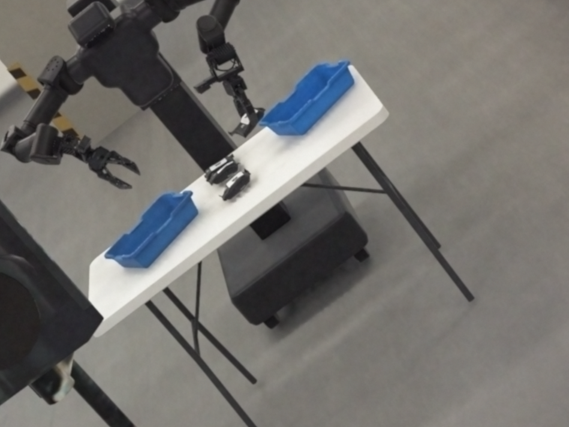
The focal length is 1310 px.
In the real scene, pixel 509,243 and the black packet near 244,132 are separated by 3 feet, point to point.
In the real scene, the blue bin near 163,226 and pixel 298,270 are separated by 3 feet, point to point.
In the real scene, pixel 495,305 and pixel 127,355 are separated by 7 feet, point to point.
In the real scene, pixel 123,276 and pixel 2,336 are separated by 5 feet, point to point.
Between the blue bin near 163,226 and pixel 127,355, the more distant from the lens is pixel 127,355.
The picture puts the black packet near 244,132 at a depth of 14 feet.
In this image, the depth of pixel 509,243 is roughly 15 feet.
